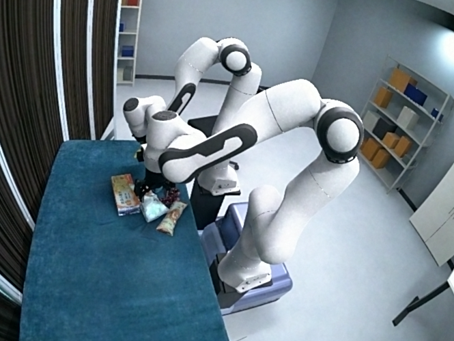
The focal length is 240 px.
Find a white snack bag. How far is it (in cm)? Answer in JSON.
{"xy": [151, 204], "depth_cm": 99.0}
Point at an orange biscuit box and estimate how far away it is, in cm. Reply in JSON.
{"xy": [121, 199], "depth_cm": 98.2}
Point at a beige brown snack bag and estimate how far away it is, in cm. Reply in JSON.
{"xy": [168, 223], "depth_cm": 96.0}
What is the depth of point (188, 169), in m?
0.551
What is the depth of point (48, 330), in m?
0.541
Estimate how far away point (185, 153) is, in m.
0.540
